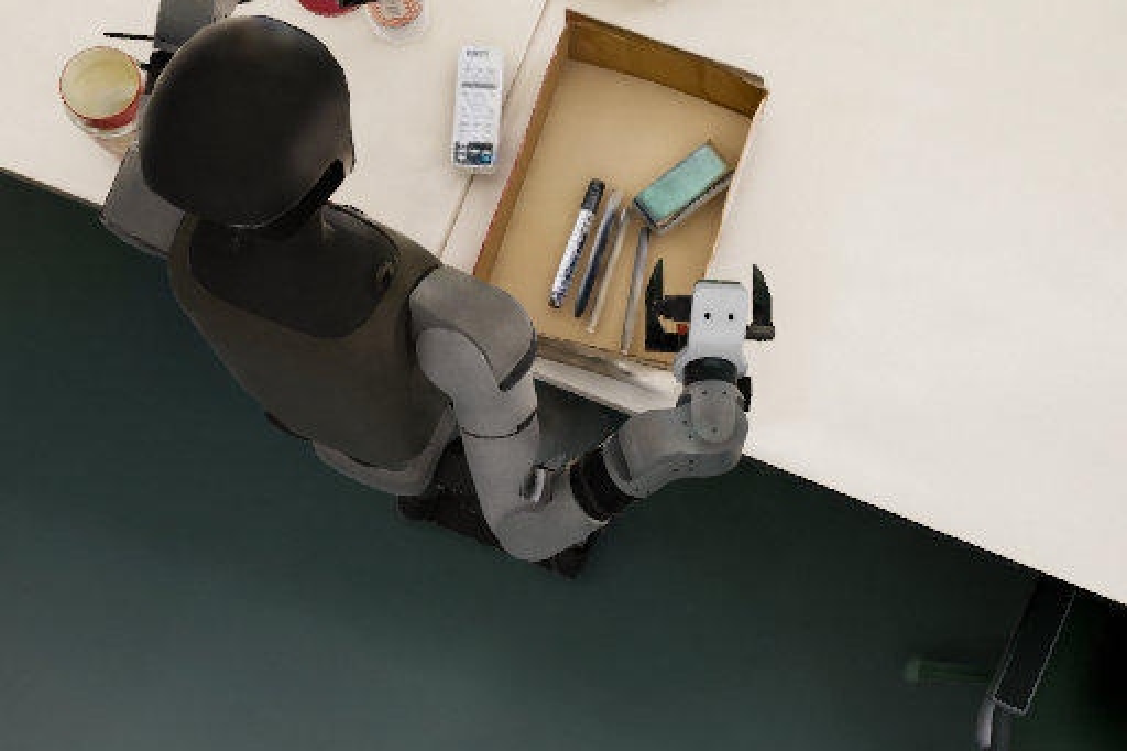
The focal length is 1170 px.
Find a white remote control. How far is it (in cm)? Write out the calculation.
Location: (478, 120)
Edge pixels: (472, 173), (482, 46)
Apparent size = sqrt((482 - 472)^2 + (173 - 46)^2) = 127 px
True size ≈ 14.1 cm
Distance from the camera = focal length * true size / apparent size = 1170 * 14.1 / 127 = 129.9 cm
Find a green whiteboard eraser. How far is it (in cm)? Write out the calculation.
Location: (707, 183)
Edge pixels: (643, 221), (726, 156)
Apparent size = sqrt((726 - 643)^2 + (221 - 156)^2) = 105 px
True size ≈ 11.1 cm
Distance from the camera = focal length * true size / apparent size = 1170 * 11.1 / 105 = 123.7 cm
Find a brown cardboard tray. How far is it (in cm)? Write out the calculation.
Location: (657, 104)
Edge pixels: (562, 362), (669, 44)
Apparent size = sqrt((669 - 562)^2 + (362 - 44)^2) = 336 px
True size ≈ 35.1 cm
Distance from the camera = focal length * true size / apparent size = 1170 * 35.1 / 336 = 122.2 cm
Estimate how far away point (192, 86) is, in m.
0.71
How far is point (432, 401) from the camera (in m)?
1.04
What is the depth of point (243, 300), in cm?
88.2
